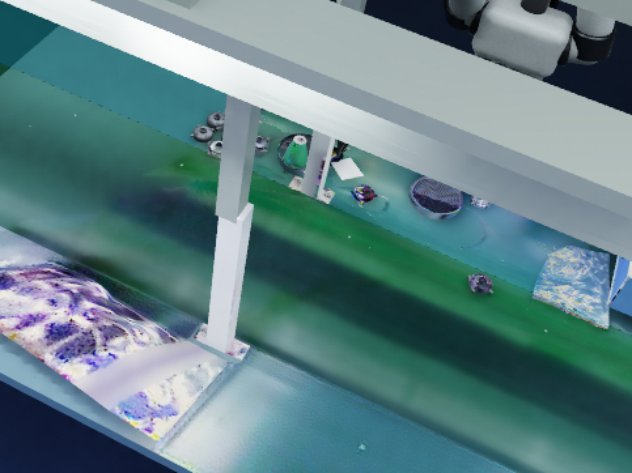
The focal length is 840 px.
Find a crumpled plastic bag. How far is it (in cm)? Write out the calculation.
Location: (565, 285)
Edges: (544, 264), (609, 293)
Apparent size = √((609 - 544)² + (293 - 264)²) = 71 px
Physical size ≈ 15.7 cm
Distance from the camera = focal length × physical size / apparent size = 840 × 15.7 / 71 = 185.7 cm
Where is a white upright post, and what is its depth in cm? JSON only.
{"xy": [317, 180], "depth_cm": 199.8}
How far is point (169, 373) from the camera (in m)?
1.638
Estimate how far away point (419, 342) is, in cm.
180.7
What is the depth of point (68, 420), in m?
2.390
